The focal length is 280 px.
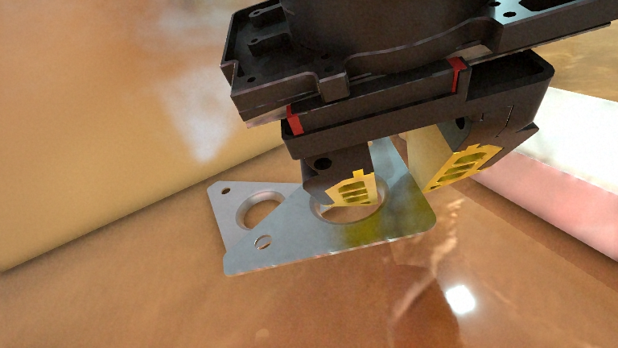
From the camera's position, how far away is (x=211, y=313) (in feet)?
0.585

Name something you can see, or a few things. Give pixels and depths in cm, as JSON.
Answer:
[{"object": "triangular bracket", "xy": [299, 218], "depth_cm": 15.0}]

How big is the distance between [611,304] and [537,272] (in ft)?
0.094

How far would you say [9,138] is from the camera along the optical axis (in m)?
0.192

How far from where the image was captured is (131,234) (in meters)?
0.258

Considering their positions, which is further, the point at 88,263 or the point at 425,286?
the point at 88,263

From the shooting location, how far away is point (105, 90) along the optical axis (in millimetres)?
199

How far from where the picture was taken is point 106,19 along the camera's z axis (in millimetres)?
174

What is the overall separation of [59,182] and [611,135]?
384mm

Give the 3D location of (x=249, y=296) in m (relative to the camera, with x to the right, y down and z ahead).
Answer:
(-0.039, 0.079, 0.181)

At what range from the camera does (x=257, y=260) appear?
0.442 feet

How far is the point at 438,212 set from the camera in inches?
7.72

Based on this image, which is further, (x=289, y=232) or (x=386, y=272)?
(x=386, y=272)

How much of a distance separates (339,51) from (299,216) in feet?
0.324

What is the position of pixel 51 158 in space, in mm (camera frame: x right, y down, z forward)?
(-196, -12, 213)

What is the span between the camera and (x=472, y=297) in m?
0.149

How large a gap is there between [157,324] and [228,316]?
50 mm
